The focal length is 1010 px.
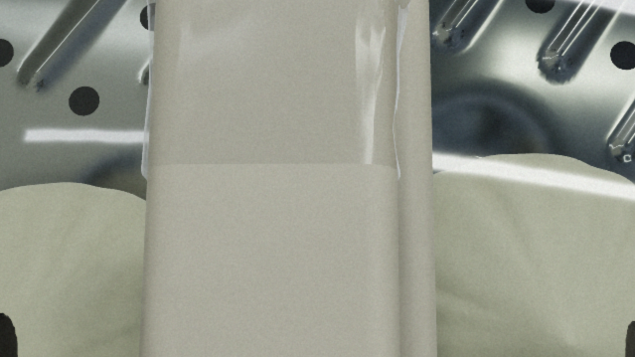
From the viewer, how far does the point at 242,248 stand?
8.6 centimetres

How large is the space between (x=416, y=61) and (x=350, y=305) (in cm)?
5.1

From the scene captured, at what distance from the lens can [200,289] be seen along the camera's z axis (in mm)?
85

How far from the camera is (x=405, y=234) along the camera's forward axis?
0.400ft

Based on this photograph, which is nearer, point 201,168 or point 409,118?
point 201,168

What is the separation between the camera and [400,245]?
12.2cm

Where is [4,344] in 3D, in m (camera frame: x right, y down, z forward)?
(-0.029, 0.015, 0.095)

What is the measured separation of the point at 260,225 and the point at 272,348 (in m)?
0.010

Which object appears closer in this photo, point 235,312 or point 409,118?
point 235,312

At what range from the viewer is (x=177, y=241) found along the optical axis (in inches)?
3.40

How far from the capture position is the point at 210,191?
8.7 centimetres

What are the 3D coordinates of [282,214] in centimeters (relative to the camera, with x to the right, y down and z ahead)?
(-0.3, 0.3, 8.7)

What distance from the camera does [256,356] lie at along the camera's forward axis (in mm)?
84

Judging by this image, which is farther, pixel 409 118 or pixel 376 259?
pixel 409 118

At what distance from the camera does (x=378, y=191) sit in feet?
0.286

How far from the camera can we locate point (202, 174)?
8.8cm

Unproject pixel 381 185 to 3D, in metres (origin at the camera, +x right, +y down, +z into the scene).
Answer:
(0.006, 0.001, 0.087)
